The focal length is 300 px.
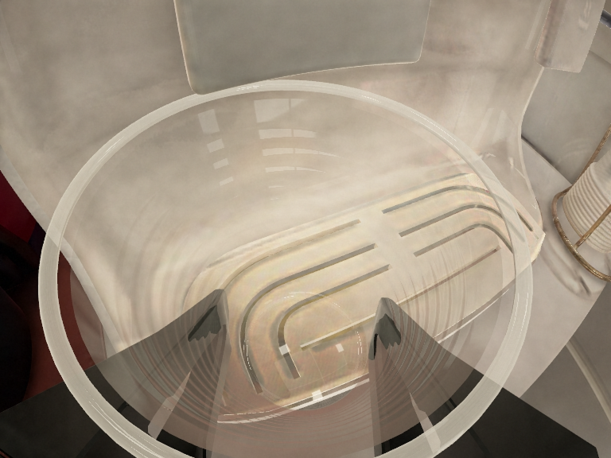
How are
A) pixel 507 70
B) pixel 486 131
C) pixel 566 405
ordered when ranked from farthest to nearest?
pixel 566 405 → pixel 486 131 → pixel 507 70

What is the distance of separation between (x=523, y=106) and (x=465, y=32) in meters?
0.09

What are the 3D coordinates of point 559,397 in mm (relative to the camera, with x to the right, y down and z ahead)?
(372, 247, 282)

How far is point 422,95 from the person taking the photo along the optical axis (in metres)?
0.15

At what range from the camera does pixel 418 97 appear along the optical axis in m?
0.15

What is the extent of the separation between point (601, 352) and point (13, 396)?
538mm

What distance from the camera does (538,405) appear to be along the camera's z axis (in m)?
0.32

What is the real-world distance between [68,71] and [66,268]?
0.16 m

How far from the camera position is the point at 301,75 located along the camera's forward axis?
0.361ft

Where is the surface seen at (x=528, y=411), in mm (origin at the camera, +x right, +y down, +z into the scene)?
(40, 33, 37)

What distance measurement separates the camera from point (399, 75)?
12.9 centimetres

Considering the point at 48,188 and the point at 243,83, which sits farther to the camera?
the point at 48,188

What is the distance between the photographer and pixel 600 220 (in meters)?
0.15

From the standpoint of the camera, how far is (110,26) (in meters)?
0.06

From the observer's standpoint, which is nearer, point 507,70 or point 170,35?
point 170,35

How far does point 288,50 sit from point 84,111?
7.6 centimetres

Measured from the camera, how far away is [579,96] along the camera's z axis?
187 mm
